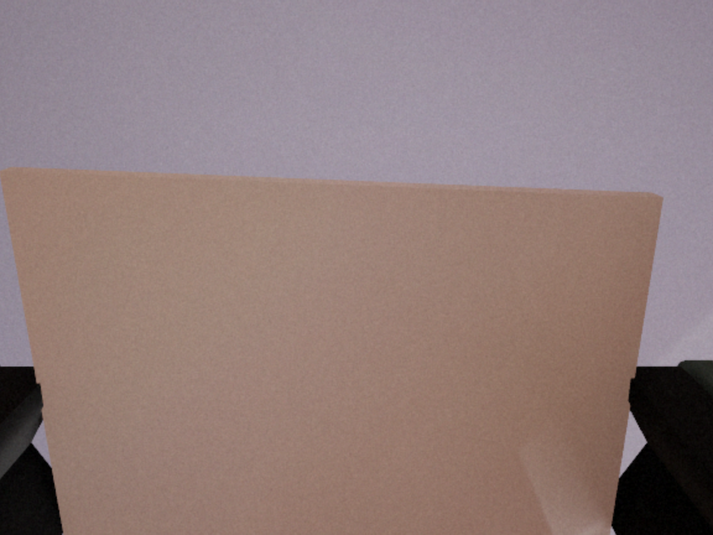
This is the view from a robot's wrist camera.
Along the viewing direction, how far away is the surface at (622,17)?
141 mm

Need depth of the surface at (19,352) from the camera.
156 mm

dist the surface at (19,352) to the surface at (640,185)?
136 mm

